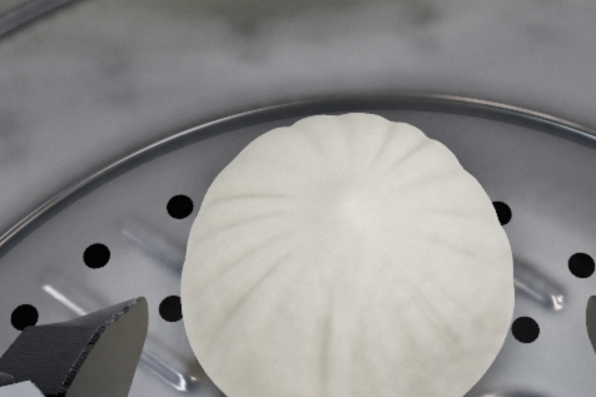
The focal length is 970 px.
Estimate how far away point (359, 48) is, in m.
0.240
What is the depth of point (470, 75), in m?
0.250
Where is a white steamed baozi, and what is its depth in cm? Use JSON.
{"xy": [347, 226], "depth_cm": 19.0}
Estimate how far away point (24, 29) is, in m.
0.194
